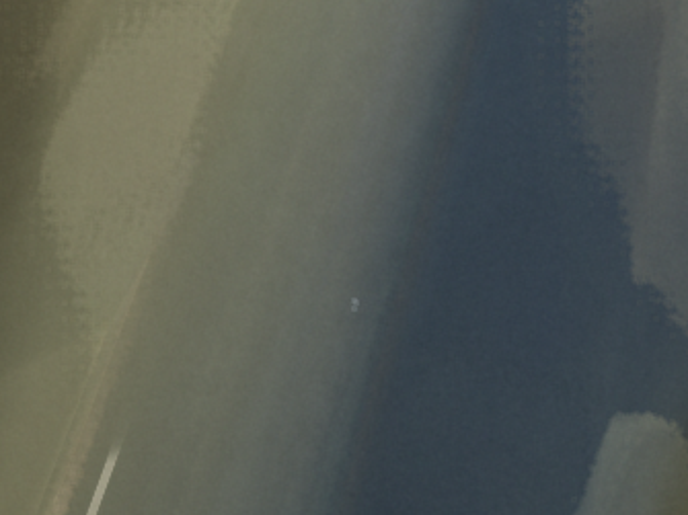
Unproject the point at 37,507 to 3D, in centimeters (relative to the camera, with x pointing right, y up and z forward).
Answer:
(-1.3, -1.0, 8.6)

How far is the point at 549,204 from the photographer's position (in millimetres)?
117

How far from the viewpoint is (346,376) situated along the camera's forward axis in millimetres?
94

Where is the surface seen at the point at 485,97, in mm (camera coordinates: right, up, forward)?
(8, 9, 110)

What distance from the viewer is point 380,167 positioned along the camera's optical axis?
101mm

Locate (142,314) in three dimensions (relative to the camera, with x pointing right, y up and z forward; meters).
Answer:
(-0.009, -0.003, 0.092)

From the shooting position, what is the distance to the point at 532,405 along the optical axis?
0.111m

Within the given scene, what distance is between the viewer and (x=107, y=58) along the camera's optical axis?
0.105 m

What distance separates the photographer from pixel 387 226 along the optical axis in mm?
99

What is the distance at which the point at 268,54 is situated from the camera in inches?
4.03

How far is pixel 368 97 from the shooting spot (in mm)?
102

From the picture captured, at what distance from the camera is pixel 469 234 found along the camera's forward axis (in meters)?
0.106

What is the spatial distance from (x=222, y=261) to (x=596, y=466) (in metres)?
0.035
